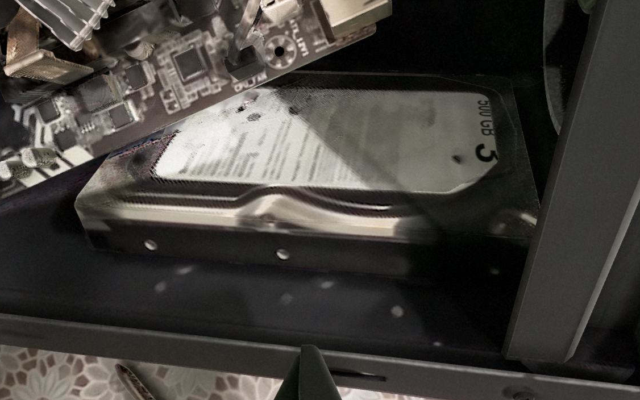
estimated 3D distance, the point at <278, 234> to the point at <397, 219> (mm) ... 36
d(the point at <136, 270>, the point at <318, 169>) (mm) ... 67
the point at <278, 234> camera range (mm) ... 162
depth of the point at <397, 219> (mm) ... 156
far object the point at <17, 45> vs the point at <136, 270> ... point at <136, 270>
